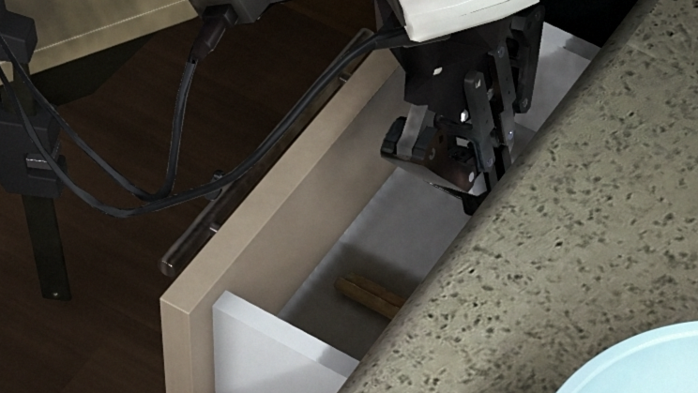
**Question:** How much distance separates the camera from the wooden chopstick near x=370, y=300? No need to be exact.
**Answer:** About 115 centimeters.

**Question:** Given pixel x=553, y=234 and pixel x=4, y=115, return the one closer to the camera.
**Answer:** I'd say pixel x=553, y=234.

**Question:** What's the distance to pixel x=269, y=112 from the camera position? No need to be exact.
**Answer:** Close to 223 centimeters.

